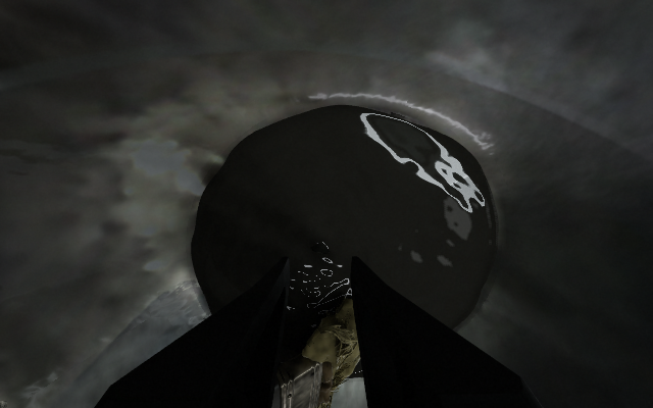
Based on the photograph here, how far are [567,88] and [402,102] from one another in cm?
6.1

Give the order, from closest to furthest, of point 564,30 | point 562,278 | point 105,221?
point 564,30 → point 105,221 → point 562,278

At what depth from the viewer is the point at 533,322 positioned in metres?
0.131

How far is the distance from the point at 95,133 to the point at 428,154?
149 millimetres

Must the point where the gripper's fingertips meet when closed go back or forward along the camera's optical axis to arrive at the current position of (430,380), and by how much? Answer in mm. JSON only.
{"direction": "back", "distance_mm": 74}

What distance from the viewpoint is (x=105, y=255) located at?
0.336ft

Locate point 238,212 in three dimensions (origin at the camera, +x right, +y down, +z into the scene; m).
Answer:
(-0.053, 0.005, 0.130)

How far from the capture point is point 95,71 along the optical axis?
0.066 m

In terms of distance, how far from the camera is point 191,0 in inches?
2.50

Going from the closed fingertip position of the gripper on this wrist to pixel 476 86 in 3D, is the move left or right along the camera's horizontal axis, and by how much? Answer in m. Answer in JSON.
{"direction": "right", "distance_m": 0.070}

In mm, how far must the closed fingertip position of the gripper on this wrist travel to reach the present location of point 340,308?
43

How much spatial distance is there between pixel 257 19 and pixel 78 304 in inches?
5.60

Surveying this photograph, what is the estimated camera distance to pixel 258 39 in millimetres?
80

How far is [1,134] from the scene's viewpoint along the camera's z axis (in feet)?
0.205

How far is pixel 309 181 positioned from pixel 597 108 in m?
0.123

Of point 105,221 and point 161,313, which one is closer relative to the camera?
point 105,221

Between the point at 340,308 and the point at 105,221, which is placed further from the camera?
the point at 340,308

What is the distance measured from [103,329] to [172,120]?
0.355 ft

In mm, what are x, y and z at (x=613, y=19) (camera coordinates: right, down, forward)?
(84, -54, 63)

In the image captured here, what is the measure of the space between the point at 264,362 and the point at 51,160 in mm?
104

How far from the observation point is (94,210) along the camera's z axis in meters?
0.092

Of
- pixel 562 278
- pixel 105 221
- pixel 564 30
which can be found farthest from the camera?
pixel 562 278

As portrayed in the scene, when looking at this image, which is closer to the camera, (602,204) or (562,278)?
(602,204)

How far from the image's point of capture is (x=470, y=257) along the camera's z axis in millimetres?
143

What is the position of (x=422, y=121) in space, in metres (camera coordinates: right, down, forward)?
(0.053, -0.045, 0.119)

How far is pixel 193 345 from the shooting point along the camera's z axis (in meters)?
0.048

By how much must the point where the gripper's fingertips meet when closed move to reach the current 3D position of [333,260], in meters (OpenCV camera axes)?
(0.008, 0.004, 0.027)
